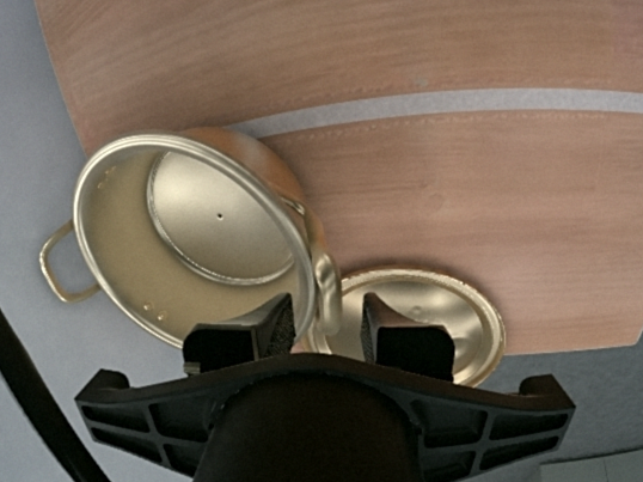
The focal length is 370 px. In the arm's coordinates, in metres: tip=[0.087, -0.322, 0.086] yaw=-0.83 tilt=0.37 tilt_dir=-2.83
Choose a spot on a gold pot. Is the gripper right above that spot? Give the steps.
Gold pot: at (177, 202)
Where the gripper would land: (329, 306)
Offset right in the image: about -0.125 m
Offset up in the image: about 0.015 m
Image right, in the arm's axes = (cos(yaw), sin(yaw)) = (cos(-0.83), sin(-0.83)) = (0.675, -0.738)
Image up, in the arm's axes = (-sin(yaw), cos(yaw)) = (0.738, 0.675)
Move = offset right * image right + offset up * image up = -0.125 * (0.675, -0.738) + 0.015 * (0.738, 0.675) = (-0.073, 0.102) m
Goal = tip + move = (0.087, -0.322) + (-0.073, 0.102) = (0.014, -0.220) m
Distance to move = sqrt((-0.073)^2 + 0.102^2) = 0.125 m
Lined up (within 0.02 m)? 0.125 >= 0.02, so no
